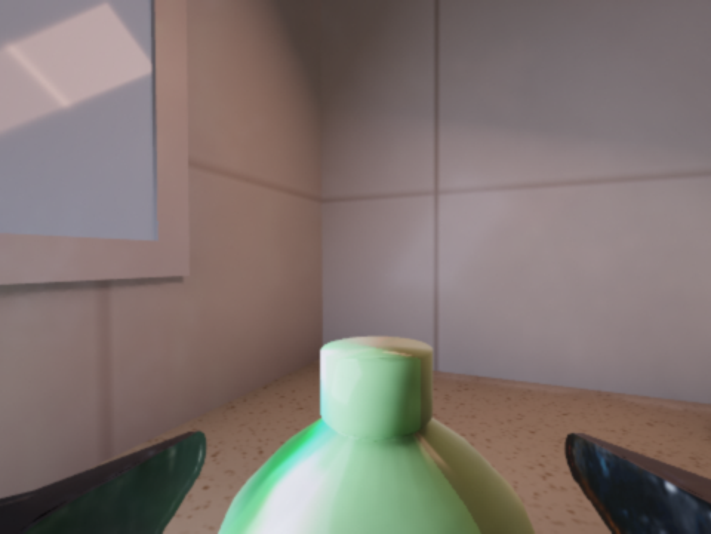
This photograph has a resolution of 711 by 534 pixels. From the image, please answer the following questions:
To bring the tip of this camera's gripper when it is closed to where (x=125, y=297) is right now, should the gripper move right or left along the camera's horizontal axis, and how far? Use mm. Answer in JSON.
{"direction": "left", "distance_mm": 305}

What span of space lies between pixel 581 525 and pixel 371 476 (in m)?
0.38

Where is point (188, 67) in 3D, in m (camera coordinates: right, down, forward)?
(-0.255, -0.308, 0.578)

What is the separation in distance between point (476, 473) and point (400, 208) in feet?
2.54

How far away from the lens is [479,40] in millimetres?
756

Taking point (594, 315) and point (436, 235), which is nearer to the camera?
point (594, 315)

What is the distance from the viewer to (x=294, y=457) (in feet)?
0.32

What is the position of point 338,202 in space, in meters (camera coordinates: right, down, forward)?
(-0.040, -0.162, 0.912)

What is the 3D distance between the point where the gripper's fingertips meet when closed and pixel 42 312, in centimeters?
48.4

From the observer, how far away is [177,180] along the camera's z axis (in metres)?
0.55

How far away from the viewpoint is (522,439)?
0.49 m

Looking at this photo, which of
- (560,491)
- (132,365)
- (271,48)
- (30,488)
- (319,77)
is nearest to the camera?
(560,491)

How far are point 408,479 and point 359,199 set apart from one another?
32.71 inches

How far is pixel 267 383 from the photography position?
74.9 centimetres

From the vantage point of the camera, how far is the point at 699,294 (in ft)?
1.97

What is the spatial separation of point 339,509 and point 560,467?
0.47 metres

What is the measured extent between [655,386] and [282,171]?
0.83 metres

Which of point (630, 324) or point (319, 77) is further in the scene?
point (319, 77)

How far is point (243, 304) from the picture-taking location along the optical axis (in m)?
0.69

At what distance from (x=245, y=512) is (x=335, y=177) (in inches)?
34.23

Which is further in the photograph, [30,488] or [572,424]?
[572,424]

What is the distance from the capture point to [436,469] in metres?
0.09

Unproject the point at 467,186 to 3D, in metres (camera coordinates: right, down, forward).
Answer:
(0.244, -0.176, 0.773)

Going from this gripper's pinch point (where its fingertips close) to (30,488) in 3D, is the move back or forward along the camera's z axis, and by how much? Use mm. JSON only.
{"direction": "forward", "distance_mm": 333}

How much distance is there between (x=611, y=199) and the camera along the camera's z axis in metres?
0.66

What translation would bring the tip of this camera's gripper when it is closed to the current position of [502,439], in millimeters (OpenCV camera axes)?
(201, 206, 422)

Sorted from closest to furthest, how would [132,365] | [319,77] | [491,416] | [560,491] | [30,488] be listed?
[560,491] → [30,488] → [132,365] → [491,416] → [319,77]
